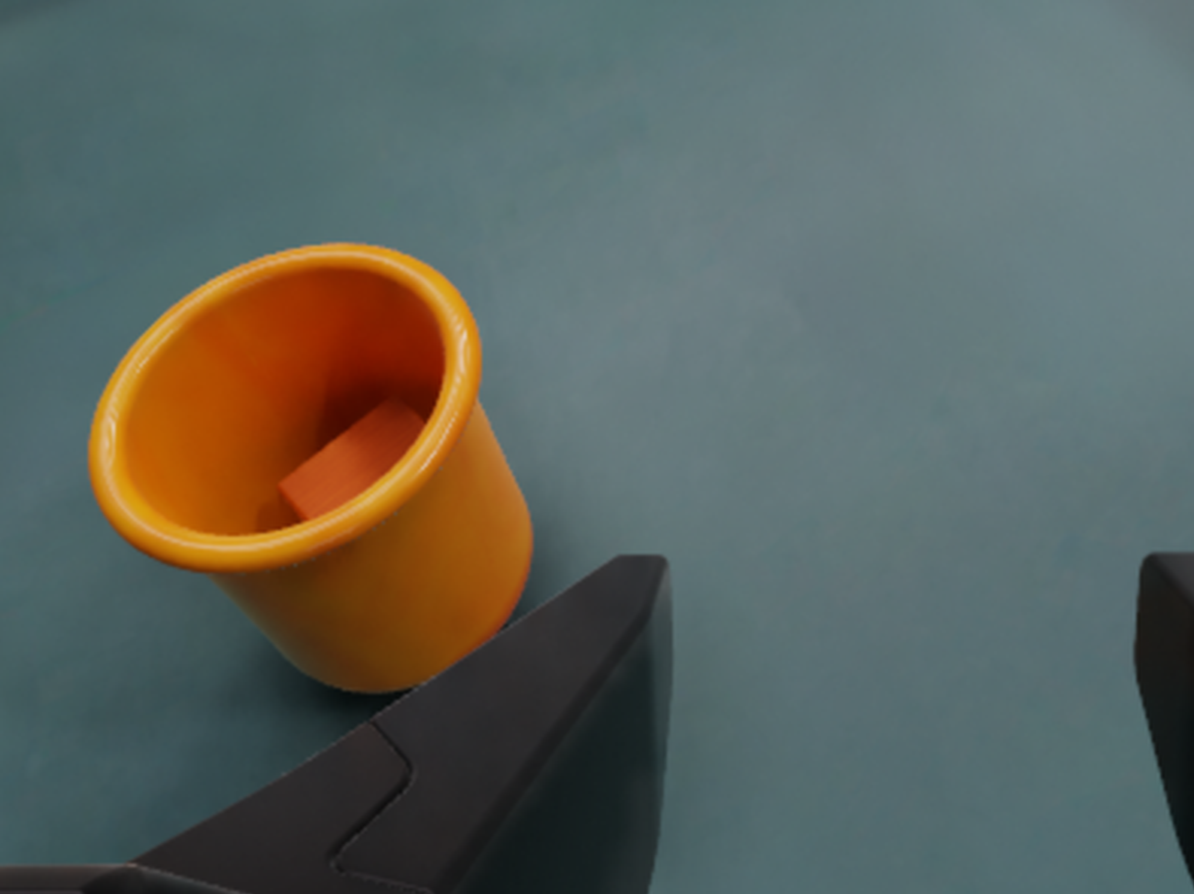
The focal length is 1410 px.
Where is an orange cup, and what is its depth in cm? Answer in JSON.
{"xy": [334, 583], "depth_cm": 21.0}
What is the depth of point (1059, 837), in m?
0.22
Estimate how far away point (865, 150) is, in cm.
32.2
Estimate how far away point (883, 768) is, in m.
0.23
